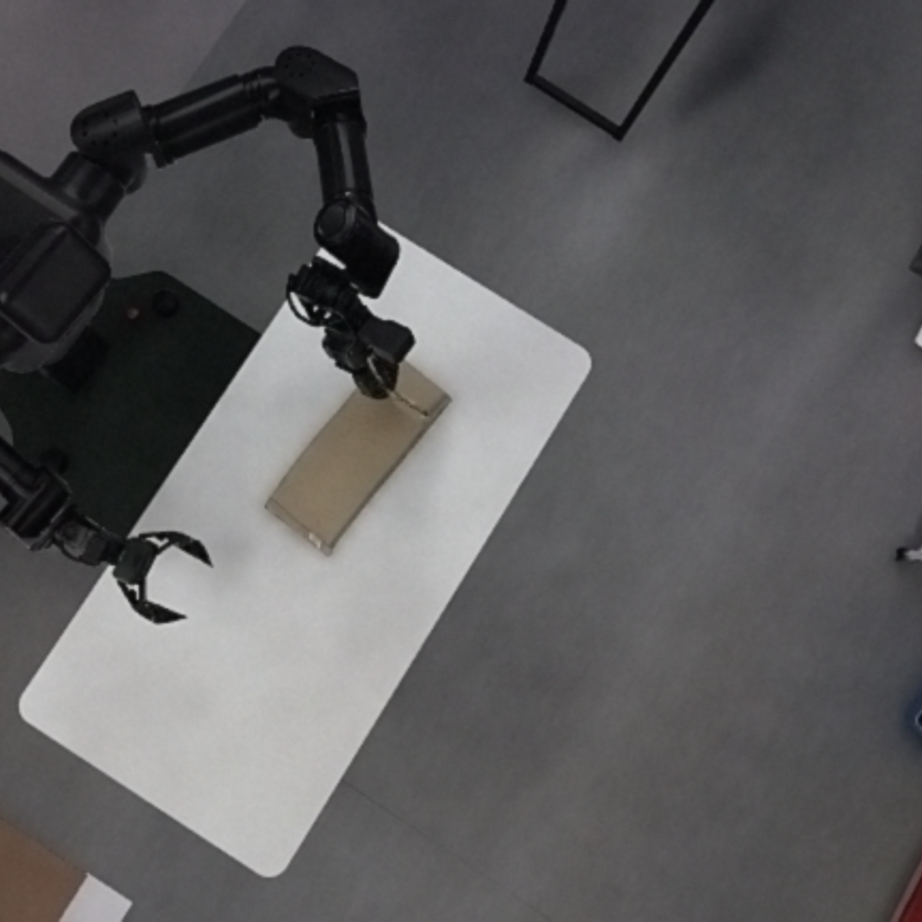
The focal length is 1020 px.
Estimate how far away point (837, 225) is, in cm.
298.7
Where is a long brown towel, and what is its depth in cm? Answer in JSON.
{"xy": [385, 425], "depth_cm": 201.9}
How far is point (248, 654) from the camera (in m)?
1.954
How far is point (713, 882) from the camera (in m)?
2.706
